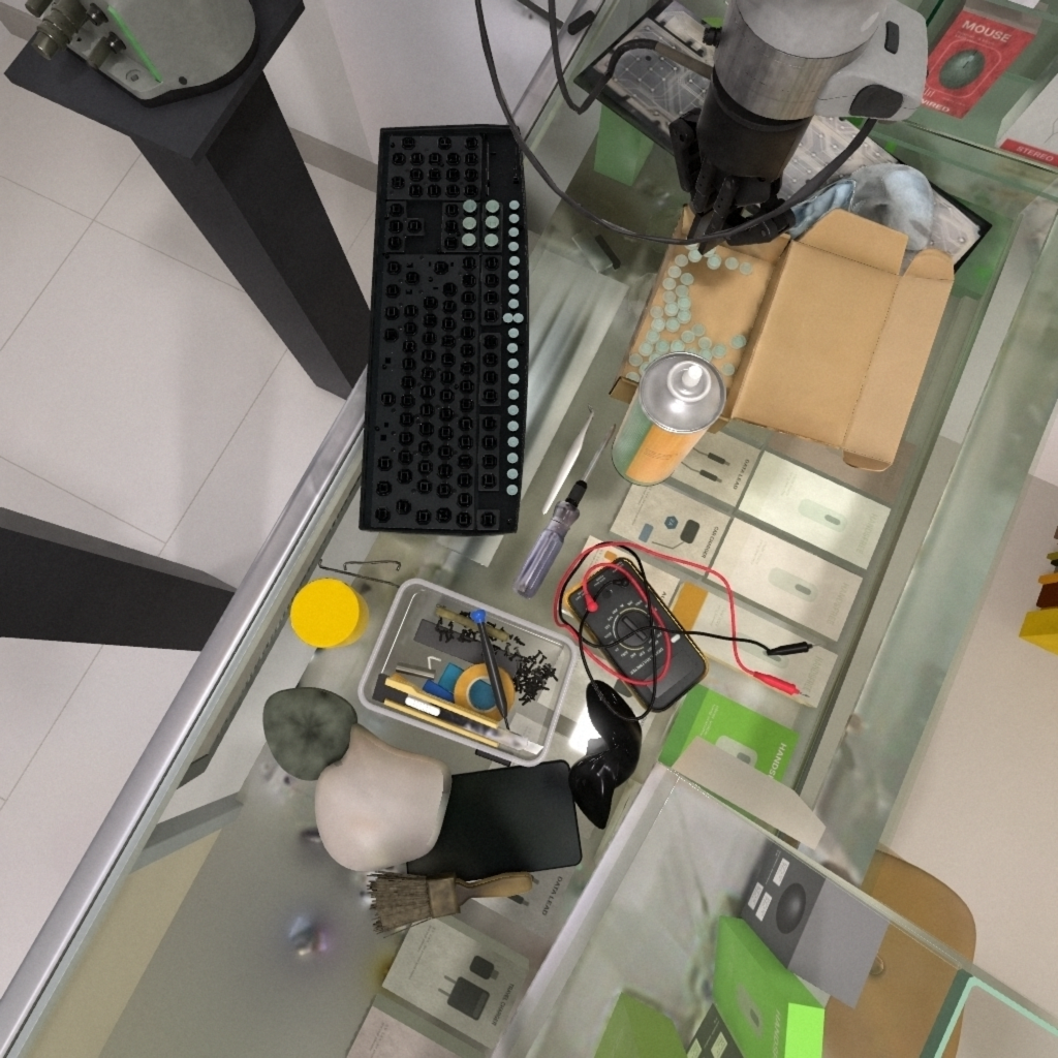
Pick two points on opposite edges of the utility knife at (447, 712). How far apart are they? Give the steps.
Actual size ~ 15.3 cm
Edges: (376, 685), (541, 749)
Apparent size = sqrt((541 - 376)**2 + (749 - 685)**2) = 177 px
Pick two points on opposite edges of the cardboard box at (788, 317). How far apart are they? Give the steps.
Actual size ~ 20.7 cm
Edges: (752, 424), (822, 218)
Apparent size = sqrt((822 - 752)**2 + (424 - 218)**2) = 218 px
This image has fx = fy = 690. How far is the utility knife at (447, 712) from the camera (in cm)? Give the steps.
Distance = focal length * actual size / apparent size = 690 * 15.3 / 177 = 59.6 cm
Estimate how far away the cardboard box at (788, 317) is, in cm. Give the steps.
Distance = focal length * actual size / apparent size = 690 * 20.7 / 218 = 65.5 cm
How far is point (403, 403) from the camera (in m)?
0.659
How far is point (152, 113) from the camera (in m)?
0.726
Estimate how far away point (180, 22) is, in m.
0.666
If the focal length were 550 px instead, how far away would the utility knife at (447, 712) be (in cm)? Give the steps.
Distance = focal length * actual size / apparent size = 550 * 15.3 / 177 = 47.5 cm
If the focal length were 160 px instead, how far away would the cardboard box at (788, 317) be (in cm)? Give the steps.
Distance = focal length * actual size / apparent size = 160 * 20.7 / 218 = 15.2 cm
